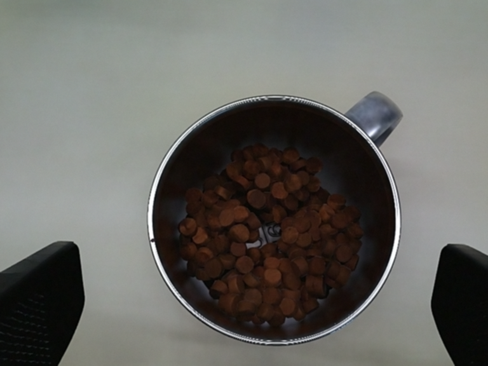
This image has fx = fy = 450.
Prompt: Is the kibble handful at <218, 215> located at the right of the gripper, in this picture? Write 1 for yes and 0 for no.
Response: 0

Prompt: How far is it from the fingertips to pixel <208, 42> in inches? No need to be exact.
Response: 6

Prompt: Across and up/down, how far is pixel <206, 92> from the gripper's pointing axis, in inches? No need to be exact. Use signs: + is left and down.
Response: [1, -1]

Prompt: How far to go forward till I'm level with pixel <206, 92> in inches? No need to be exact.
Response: 5

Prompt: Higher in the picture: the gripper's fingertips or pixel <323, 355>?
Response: the gripper's fingertips

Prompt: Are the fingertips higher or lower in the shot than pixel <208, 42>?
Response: lower

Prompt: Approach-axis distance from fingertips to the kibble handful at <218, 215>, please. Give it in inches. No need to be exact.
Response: 2

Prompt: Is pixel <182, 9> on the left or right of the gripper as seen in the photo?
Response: left

